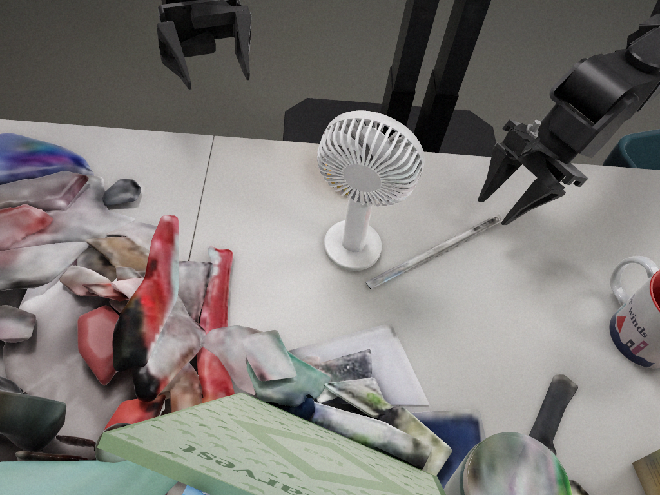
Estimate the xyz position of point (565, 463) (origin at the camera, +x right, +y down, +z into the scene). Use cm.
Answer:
(24.5, 22.5, 62.5)

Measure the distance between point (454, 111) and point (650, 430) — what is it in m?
1.27

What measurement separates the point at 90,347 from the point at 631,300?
587 millimetres

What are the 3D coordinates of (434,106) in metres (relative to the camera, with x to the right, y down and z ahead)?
(0.229, -0.307, 1.314)

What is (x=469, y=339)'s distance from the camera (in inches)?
27.35

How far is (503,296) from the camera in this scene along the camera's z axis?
0.73m

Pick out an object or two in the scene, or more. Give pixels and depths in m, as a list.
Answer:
- long thin wrapped straw [402, 266]: 0.733 m
- red black packet [155, 310]: 0.598 m
- white desk fan [351, 243]: 0.721 m

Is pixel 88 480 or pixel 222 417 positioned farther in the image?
pixel 88 480

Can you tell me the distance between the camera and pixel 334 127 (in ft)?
1.99

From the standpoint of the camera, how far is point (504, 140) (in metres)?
0.64

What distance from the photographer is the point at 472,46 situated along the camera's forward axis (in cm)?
118.5

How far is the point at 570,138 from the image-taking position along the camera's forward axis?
2.173ft

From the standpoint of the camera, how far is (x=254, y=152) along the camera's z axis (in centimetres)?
82.2

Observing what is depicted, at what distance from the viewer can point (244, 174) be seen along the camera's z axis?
79.8 centimetres

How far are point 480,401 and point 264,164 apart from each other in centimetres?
40.8

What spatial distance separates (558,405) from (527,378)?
0.138ft

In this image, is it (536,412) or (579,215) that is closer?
(536,412)

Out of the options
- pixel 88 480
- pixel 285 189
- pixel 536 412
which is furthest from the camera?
pixel 285 189
